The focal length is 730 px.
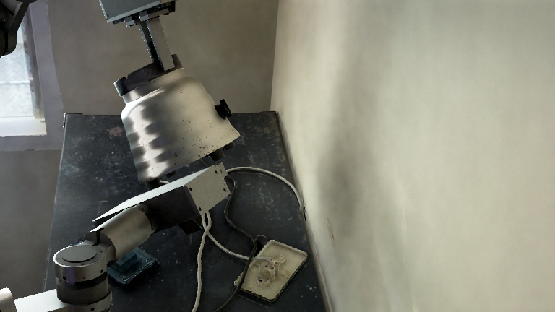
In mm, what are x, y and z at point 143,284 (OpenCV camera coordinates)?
(-209, 200, 1138)

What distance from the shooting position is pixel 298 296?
1135mm

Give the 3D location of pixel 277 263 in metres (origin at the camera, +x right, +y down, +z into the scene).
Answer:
(-0.001, 0.171, 1.159)

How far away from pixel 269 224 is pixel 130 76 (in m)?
0.35

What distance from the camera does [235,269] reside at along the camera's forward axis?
1.18 metres

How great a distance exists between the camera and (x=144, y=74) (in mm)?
1123

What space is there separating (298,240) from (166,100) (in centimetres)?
33.0

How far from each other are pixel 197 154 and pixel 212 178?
0.549 feet

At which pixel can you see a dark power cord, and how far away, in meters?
[242, 231], 1.232 meters

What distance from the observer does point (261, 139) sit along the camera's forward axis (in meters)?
1.46

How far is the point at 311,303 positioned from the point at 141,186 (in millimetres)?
398

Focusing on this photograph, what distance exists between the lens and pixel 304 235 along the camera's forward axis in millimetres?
1245

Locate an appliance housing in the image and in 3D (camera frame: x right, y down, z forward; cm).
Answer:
(168,133), at (-16.5, -3.4, 111.0)

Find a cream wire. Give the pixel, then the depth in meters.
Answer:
[203,238], 1.219 meters

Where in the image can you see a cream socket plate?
(286,256)

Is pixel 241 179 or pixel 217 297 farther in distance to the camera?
pixel 241 179

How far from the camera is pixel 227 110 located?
1.17m

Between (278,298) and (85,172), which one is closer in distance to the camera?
(278,298)

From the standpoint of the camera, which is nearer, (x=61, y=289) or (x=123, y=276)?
(x=61, y=289)

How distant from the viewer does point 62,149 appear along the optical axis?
54.35 inches

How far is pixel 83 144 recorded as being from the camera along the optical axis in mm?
1399
